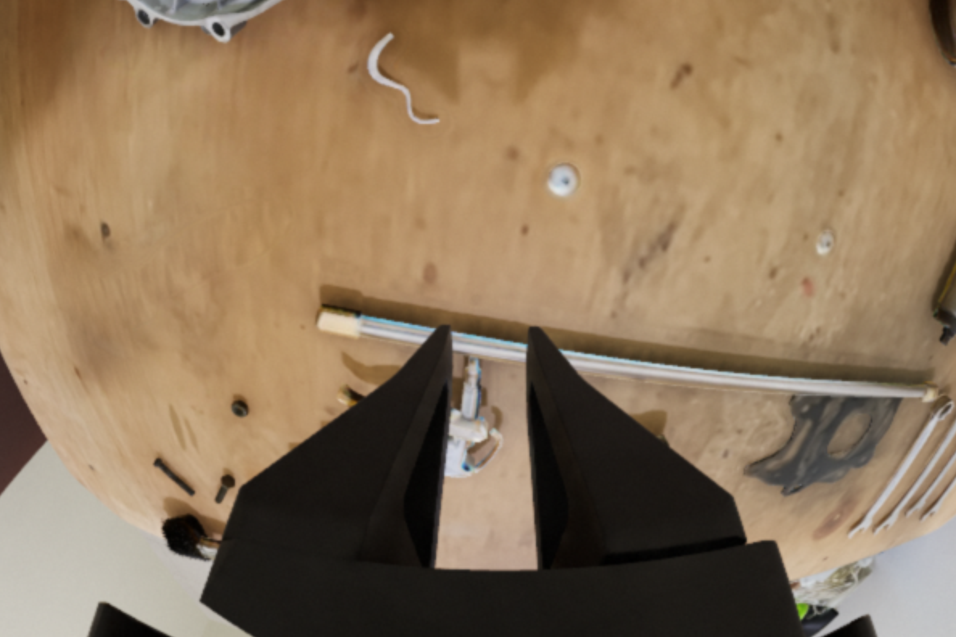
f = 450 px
Input: what is distance of the brush at 184,538 to the camera
1) 27 mm
2) 58 mm
3) 270 mm
4) 125 mm
Output: 3) 270 mm
Input: Depth to the dark grey gasket at 815,465, please.
1) 251 mm
2) 67 mm
3) 130 mm
4) 35 mm
Output: 1) 251 mm
Input: Fingertips: closer than 80 mm to the silver air blow gun at 472,425?
1) No
2) Yes
Output: 1) No
Input: Tell me how much farther the gripper must advance to line up with the long metal rod at 737,380.
1) 50 mm
2) 26 mm
Output: 1) 50 mm
Input: Say whether the surface at 321,324 is less than 200 mm from the pincer tips.
1) No
2) Yes
Output: 2) Yes
Input: left or right of the gripper, the dark grey gasket at 815,465?
1) right
2) left
Output: 1) right
